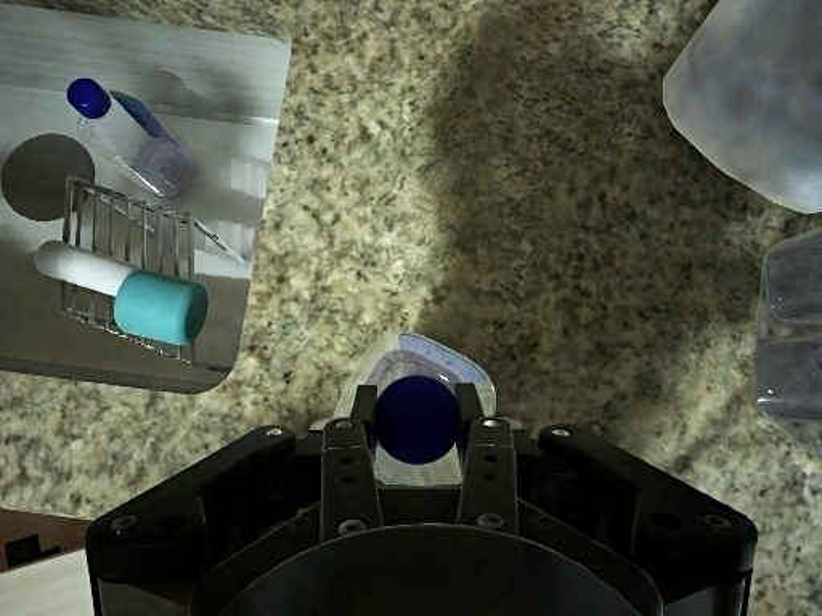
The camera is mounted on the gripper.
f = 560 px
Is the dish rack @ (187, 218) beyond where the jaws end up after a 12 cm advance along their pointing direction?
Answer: yes
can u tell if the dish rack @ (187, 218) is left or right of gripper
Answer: Left, no doubt.
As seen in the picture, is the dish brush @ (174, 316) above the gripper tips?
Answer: Yes.
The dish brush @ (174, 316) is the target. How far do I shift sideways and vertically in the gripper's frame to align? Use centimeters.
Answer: It's 17.8 cm to the left and 1.2 cm down in the gripper's frame.
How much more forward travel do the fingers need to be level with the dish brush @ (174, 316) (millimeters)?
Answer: It's 212 mm.
